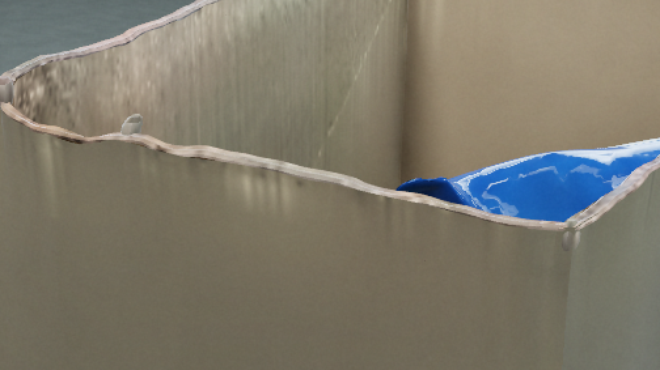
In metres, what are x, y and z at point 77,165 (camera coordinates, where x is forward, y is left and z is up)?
(0.591, 0.050, 0.004)

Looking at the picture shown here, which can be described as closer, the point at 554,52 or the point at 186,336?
the point at 186,336

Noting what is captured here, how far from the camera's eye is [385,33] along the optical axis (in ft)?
2.604

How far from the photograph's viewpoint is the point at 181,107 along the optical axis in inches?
26.87

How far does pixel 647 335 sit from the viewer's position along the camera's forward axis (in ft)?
1.988

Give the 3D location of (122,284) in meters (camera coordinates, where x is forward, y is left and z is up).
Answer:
(0.595, 0.042, -0.020)

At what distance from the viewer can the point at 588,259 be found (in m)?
0.564

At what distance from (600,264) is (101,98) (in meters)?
0.132

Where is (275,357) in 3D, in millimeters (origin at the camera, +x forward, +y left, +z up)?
(583, 11, -34)

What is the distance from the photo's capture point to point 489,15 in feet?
2.613

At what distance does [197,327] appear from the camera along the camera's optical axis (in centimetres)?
58.9

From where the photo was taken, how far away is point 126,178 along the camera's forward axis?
58.6cm

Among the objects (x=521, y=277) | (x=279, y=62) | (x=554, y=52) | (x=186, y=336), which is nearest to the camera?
(x=521, y=277)

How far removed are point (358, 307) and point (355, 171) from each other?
0.714ft

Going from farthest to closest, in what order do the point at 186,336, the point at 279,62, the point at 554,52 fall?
the point at 554,52
the point at 279,62
the point at 186,336

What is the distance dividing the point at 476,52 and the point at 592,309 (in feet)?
0.781

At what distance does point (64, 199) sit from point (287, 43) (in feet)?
0.503

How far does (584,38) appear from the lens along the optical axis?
0.785 meters

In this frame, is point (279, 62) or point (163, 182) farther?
point (279, 62)

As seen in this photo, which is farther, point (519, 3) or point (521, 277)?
point (519, 3)

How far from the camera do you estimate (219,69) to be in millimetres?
702

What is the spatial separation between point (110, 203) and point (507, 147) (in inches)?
9.09

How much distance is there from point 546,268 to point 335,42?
0.219 m
